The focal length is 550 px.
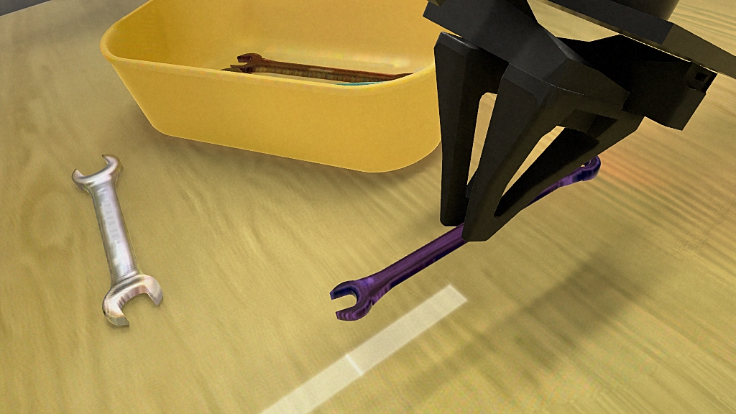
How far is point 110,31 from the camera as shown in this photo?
0.381 meters

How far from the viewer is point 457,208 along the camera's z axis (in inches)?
9.17

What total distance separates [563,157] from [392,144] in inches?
4.71

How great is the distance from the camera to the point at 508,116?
186mm

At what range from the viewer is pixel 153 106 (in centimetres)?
37.1

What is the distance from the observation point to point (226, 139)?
1.206 feet

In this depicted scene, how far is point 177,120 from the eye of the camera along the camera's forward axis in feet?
1.225

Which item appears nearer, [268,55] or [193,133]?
[193,133]

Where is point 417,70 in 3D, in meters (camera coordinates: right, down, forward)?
(0.038, -0.105, 0.423)

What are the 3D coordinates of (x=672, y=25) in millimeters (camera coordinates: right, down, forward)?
(79, -47, 142)

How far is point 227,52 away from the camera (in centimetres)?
48.0

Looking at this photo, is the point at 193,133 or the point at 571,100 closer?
the point at 571,100

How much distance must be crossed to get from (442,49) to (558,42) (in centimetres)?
4.3

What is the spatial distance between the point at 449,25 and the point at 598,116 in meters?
0.065

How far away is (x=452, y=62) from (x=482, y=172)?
42mm

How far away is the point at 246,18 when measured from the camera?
0.474 meters

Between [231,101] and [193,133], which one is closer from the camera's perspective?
[231,101]
